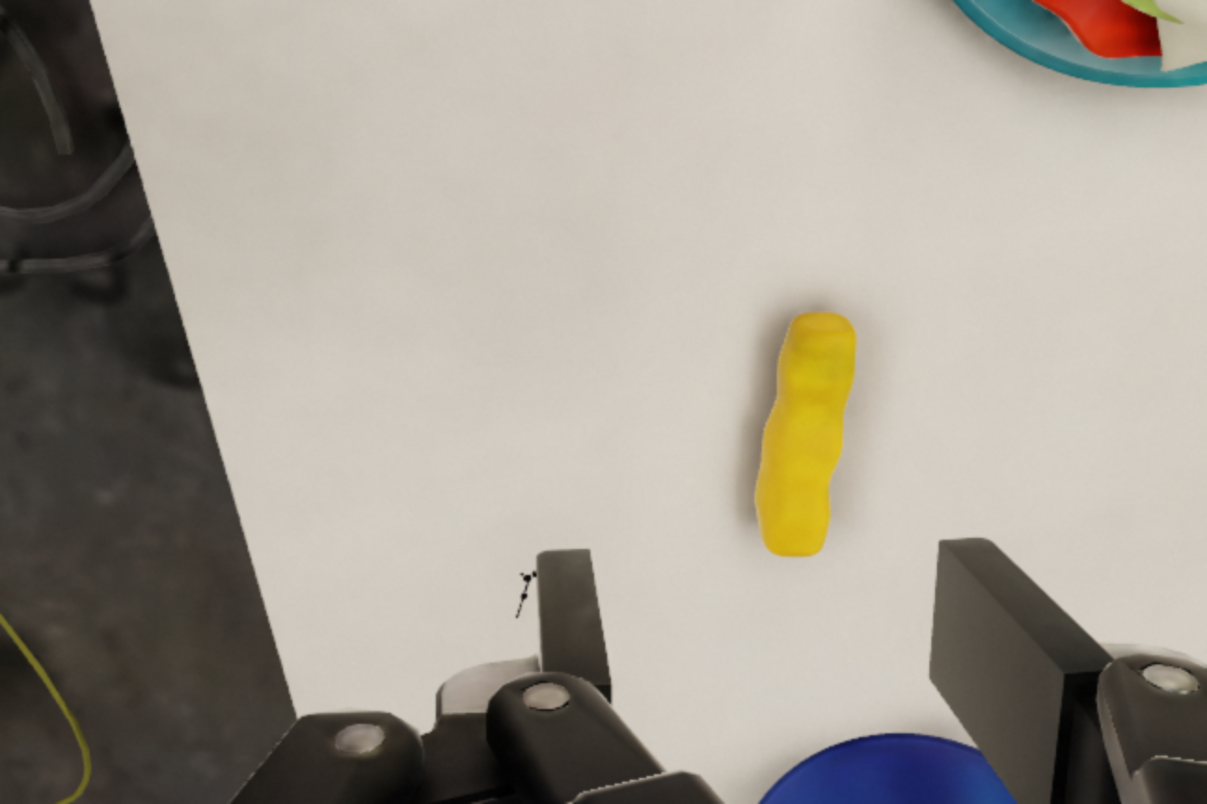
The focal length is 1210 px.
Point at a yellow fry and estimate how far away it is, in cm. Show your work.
Position in the image: (822, 360)
Edge pixels: (765, 427), (843, 440)
Size in pixels = √((843 - 765)² + (440 - 427)²) = 79 px
True size ≈ 1.5 cm
Depth = focal length · true size / size in pixels = 1210 · 1.5 / 79 = 23.0 cm
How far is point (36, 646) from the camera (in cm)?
130.6
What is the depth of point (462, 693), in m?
0.132
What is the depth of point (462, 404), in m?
0.245
